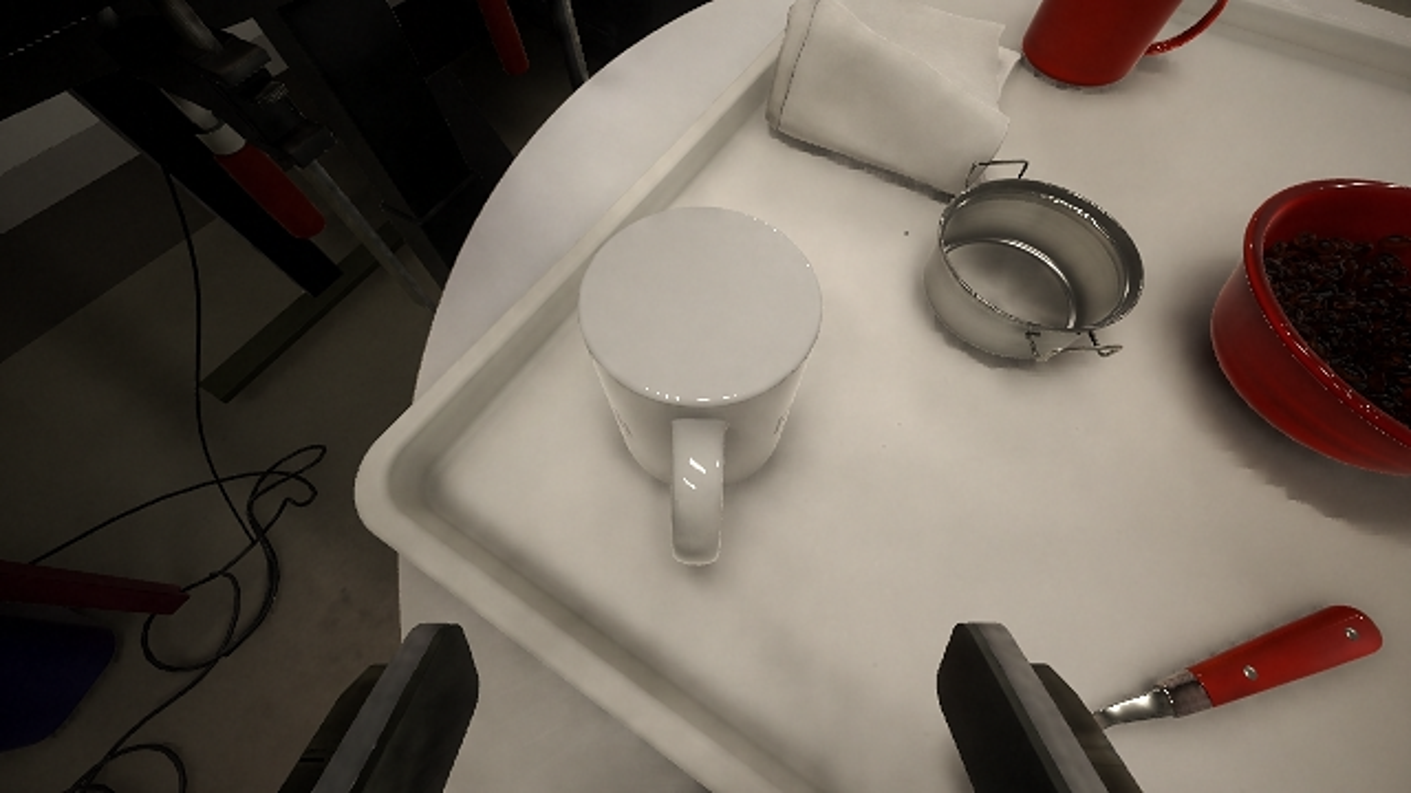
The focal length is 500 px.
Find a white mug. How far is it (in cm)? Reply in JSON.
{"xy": [715, 399], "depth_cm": 14.8}
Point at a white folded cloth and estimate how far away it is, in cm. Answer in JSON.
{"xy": [832, 69], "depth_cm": 29.2}
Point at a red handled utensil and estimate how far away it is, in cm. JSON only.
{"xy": [1317, 642], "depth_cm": 19.8}
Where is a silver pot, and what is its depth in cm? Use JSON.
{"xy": [1032, 300], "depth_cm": 28.1}
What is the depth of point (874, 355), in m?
0.268
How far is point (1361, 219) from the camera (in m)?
0.254
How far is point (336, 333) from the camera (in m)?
1.140
